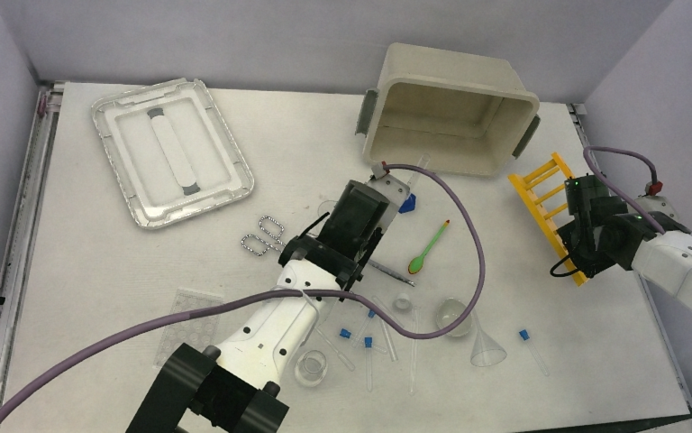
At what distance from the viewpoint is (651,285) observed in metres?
1.048

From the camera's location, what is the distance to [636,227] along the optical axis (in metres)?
0.612

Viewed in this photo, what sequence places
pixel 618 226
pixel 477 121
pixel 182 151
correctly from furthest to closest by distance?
pixel 477 121, pixel 182 151, pixel 618 226

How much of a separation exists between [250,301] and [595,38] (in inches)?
38.09

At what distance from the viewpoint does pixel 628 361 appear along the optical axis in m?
0.917

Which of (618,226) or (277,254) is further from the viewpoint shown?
(277,254)

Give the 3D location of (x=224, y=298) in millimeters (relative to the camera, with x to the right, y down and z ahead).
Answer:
(-202, 136, 838)

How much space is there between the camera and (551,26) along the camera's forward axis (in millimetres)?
1003

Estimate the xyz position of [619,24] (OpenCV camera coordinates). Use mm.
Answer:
(554, -388, 1019)

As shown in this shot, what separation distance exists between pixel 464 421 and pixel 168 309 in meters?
0.510

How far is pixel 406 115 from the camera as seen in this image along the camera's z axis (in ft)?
3.601

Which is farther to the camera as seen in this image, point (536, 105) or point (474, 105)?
point (474, 105)

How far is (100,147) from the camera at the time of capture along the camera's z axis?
93.0 cm

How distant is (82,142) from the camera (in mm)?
928

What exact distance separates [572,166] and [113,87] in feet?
3.227

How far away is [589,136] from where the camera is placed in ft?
3.996

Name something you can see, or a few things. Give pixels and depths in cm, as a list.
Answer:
- blue capped clear tube [368,387]: 80.0 cm
- yellow test tube rack [539,214]: 92.2 cm
- clear plastic funnel [482,350]: 82.0 cm
- white bin lid [180,158]: 94.4 cm
- clear glass jar [310,377]: 74.7 cm
- beige storage bin [434,109]: 108.9 cm

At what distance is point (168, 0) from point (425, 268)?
649 mm
